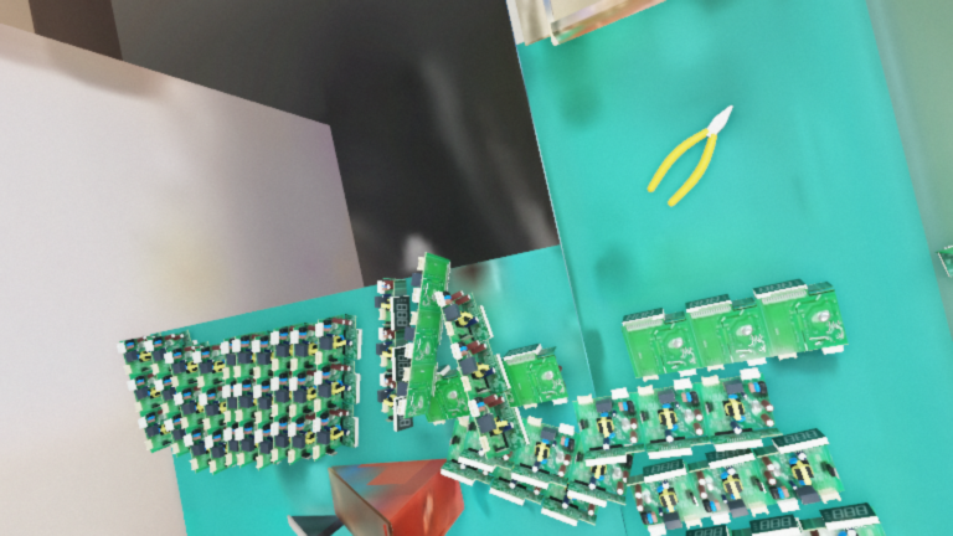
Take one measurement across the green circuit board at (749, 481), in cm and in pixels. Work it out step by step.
Real span: about 20.8 cm
Edges: (636, 506), (833, 463)
Span in the image = sqrt((833 - 636)^2 + (506 - 463)^2) = 202 px
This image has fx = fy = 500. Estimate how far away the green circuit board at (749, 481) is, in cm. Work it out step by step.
Depth = focal length * real span / span in the image = 500 * 20.8 / 202 = 51.5 cm
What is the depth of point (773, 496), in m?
0.532
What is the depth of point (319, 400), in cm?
71.9
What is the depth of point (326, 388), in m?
0.716
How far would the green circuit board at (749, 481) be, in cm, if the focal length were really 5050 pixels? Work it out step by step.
Depth = focal length * real span / span in the image = 5050 * 20.8 / 202 = 520.0 cm
